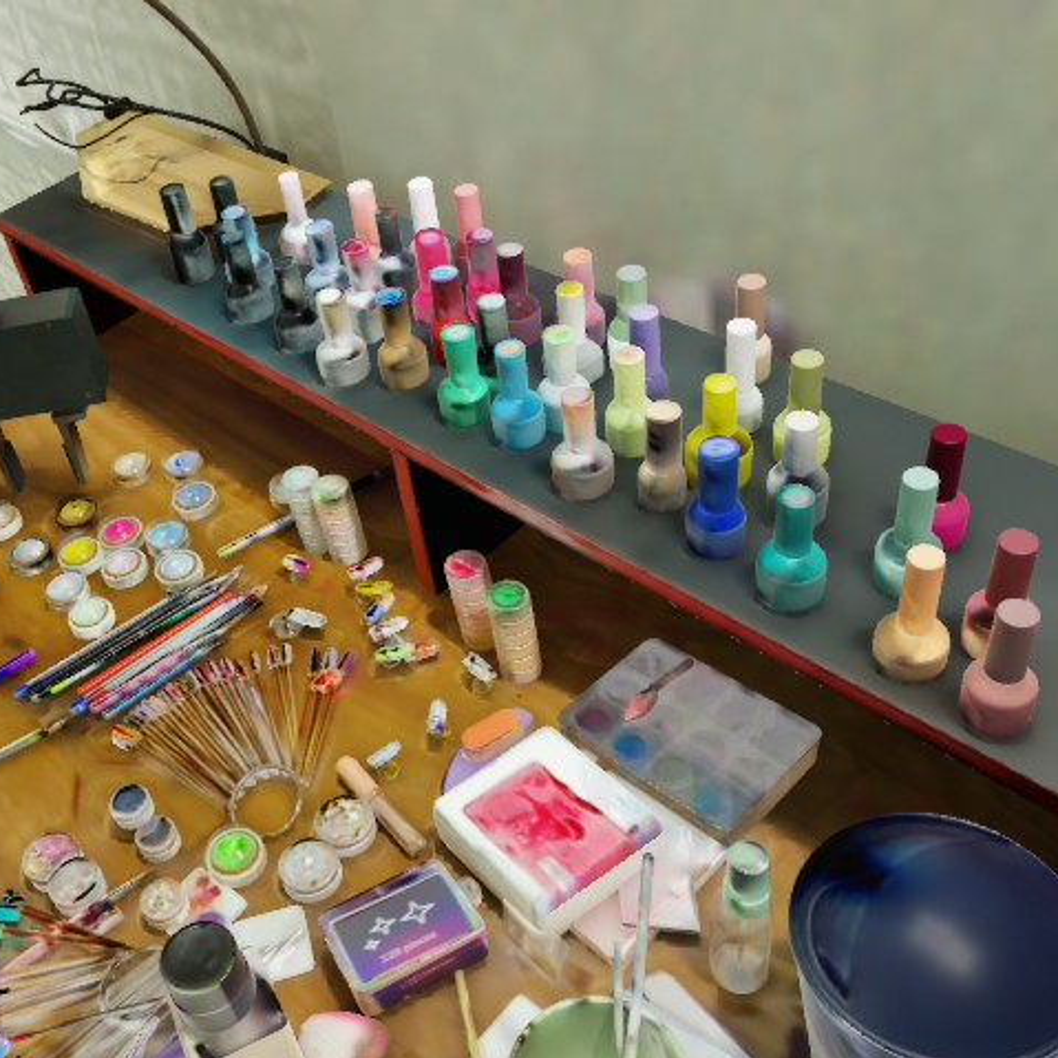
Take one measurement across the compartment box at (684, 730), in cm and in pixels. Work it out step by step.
Physical span ≈ 13.8 cm
Opposite edges: (601, 676), (784, 796)
Span in the image = √((784 − 601)² + (796 − 676)²) = 219 px
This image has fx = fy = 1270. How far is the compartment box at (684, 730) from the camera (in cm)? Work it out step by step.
Distance = focal length × physical span ÷ span in the image = 1270 × 13.8 ÷ 219 = 80.0 cm
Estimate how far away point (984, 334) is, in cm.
76.6
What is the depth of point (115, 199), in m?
1.20
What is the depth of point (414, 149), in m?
1.10
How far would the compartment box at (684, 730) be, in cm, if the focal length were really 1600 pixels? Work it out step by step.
Distance = focal length × physical span ÷ span in the image = 1600 × 13.8 ÷ 219 = 100.8 cm
